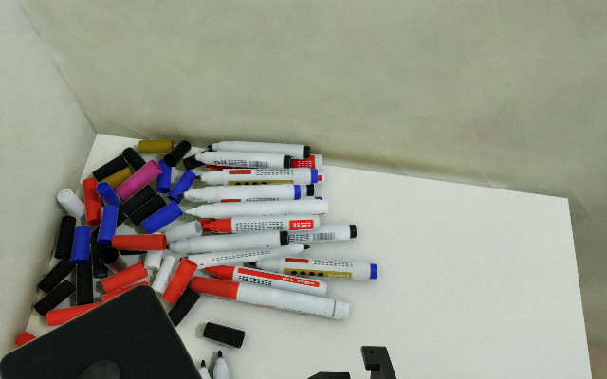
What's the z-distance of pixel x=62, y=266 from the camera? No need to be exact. The distance between the lens and pixel x=62, y=266 is 47 cm.
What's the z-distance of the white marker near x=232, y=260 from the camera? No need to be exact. The distance between the lens and the white marker near x=232, y=260 is 49 cm.
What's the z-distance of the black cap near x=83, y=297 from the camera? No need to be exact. The distance between the lens and the black cap near x=83, y=297 is 46 cm.
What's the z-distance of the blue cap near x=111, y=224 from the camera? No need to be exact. The distance between the lens and the blue cap near x=111, y=224 is 48 cm.
